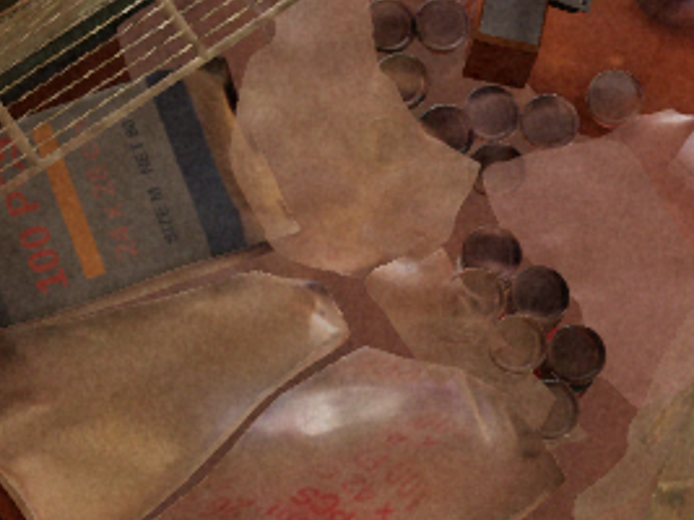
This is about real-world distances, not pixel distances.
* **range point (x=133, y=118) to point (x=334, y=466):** 0.28 metres
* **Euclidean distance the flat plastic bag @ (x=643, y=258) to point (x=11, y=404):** 0.45 metres
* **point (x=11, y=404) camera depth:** 2.91 metres
